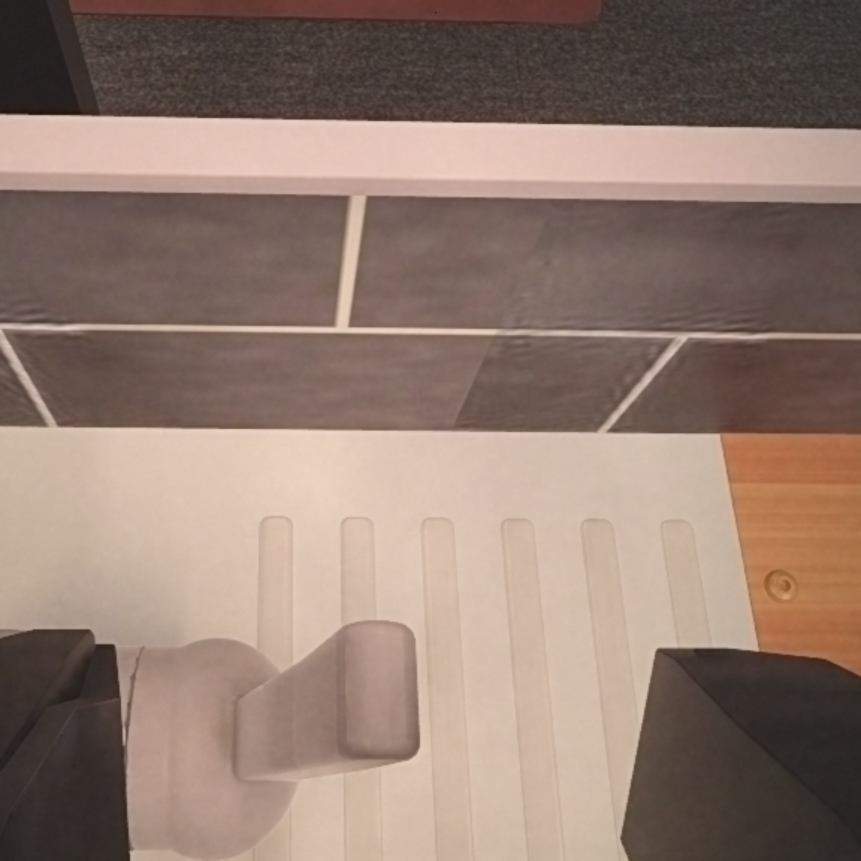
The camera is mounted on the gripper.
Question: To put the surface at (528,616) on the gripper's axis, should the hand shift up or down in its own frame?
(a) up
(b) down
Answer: b

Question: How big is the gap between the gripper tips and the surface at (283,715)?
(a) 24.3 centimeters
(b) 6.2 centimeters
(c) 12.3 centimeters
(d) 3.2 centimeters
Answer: d

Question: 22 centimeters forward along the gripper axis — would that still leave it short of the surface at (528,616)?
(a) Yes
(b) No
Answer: b

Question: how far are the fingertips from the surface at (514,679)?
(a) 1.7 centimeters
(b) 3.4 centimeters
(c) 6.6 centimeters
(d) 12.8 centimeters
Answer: d

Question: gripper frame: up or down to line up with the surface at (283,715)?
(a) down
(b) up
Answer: a

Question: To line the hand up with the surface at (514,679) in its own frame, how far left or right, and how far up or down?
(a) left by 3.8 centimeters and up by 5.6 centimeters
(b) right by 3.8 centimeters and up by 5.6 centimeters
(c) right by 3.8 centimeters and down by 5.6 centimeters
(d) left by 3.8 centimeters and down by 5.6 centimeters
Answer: c

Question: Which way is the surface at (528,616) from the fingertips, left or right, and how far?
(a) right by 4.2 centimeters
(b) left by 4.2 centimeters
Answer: a

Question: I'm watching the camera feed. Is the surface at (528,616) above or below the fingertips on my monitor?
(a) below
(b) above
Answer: b

